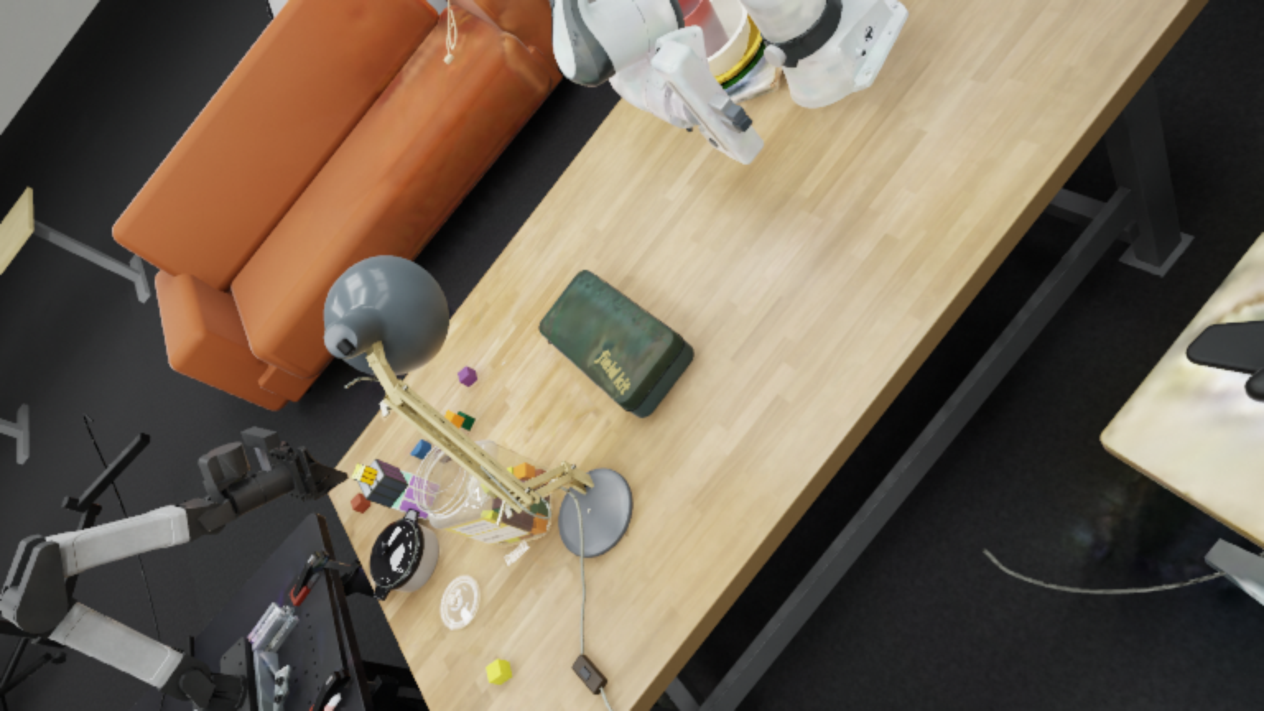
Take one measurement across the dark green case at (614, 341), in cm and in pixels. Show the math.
Actual span ≈ 13.9 cm
Edge pixels: (589, 376), (641, 307)
Apparent span = √((641 − 589)² + (376 − 307)²) = 86 px
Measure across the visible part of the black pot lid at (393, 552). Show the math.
Actual span ≈ 11.5 cm
Edge pixels: (378, 584), (409, 521)
Apparent span = √((409 − 378)² + (584 − 521)²) = 70 px
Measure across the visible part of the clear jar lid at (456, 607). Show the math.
Actual span ≈ 8.8 cm
Edge pixels: (447, 627), (472, 577)
Apparent span = √((472 − 447)² + (627 − 577)²) = 56 px
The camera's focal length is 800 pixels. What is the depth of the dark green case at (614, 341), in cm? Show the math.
Depth = focal length × actual span / apparent span = 800 × 13.9 / 86 = 129.3 cm
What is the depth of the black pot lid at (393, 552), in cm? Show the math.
Depth = focal length × actual span / apparent span = 800 × 11.5 / 70 = 131.4 cm
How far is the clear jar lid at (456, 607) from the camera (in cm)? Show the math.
Depth = focal length × actual span / apparent span = 800 × 8.8 / 56 = 125.7 cm
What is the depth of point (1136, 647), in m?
1.36
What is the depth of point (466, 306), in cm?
169.1
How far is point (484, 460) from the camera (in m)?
1.00
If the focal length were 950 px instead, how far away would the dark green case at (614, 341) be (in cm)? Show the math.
Depth = focal length × actual span / apparent span = 950 × 13.9 / 86 = 153.5 cm
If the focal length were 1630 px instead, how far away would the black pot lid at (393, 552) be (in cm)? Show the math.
Depth = focal length × actual span / apparent span = 1630 × 11.5 / 70 = 267.8 cm
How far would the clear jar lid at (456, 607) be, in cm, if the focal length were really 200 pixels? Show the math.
Depth = focal length × actual span / apparent span = 200 × 8.8 / 56 = 31.4 cm
